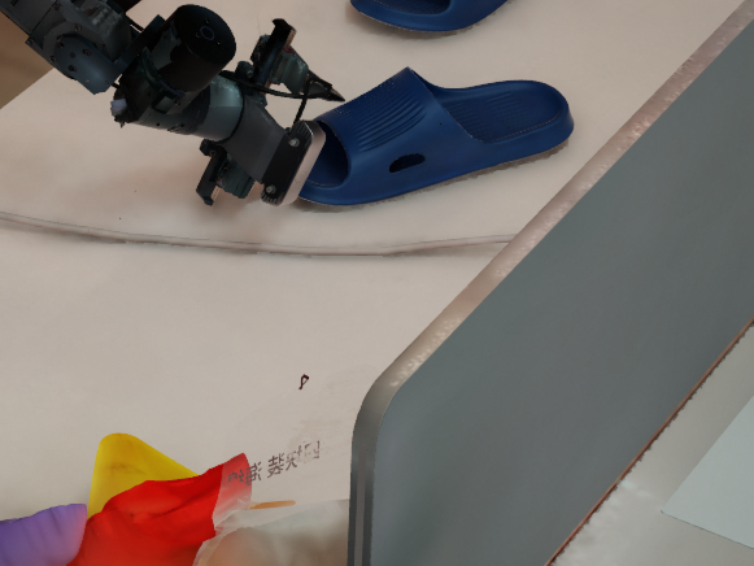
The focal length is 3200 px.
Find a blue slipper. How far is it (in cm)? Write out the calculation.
Position in the image: (514, 121)
Endpoints: (408, 66), (443, 182)
Apparent size = sqrt((443 - 408)^2 + (182 - 66)^2) = 121 px
Actual size: about 10.7 cm
Depth = focal length * actual size / apparent size = 3200 * 10.7 / 121 = 283.0 cm
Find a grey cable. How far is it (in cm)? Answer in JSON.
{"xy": [365, 251], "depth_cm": 271.6}
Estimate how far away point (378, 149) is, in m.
2.765
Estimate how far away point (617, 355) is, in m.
2.361
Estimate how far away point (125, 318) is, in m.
2.638
